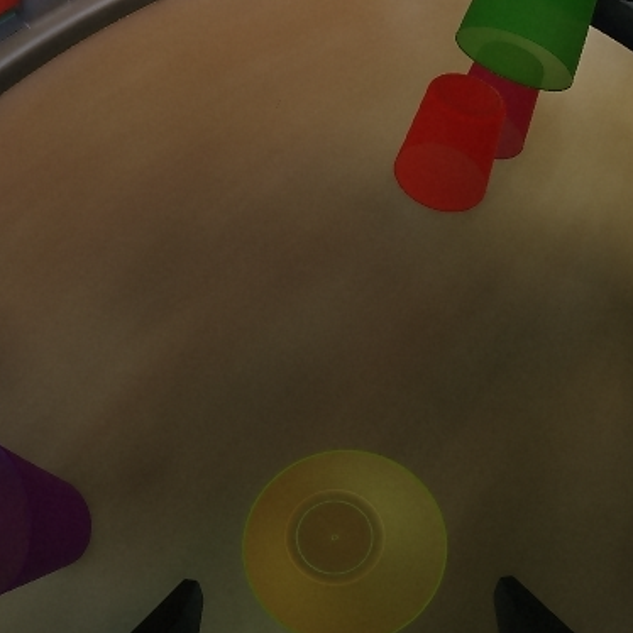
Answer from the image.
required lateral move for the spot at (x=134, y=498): left
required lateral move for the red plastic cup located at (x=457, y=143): right
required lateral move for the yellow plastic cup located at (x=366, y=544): right
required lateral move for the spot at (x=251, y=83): left
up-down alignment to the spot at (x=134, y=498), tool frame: 57 mm down
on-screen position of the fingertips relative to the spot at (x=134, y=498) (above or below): below
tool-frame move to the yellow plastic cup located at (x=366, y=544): 12 mm to the right; 75 mm down; 93 mm forward
